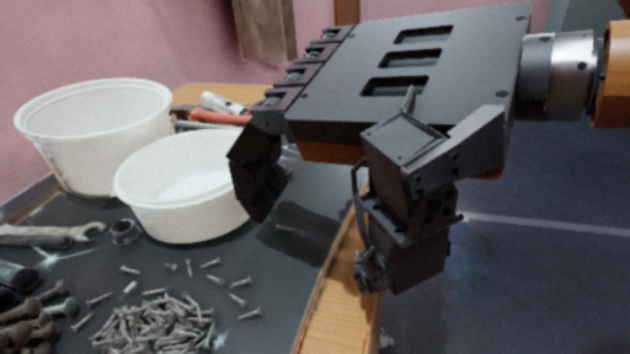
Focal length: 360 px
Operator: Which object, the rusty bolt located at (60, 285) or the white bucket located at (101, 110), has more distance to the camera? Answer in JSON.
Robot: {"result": "white bucket"}
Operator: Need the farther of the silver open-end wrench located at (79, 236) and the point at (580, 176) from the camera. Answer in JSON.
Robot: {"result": "point at (580, 176)"}
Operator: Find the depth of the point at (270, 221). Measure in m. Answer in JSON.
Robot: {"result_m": 0.363}
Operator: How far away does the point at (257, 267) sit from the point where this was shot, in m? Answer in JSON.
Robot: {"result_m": 0.314}
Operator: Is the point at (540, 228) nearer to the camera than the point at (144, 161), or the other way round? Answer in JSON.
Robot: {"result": "point at (144, 161)"}
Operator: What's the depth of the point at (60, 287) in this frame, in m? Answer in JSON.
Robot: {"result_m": 0.297}
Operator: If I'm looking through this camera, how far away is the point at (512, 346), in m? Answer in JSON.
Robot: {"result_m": 1.005}
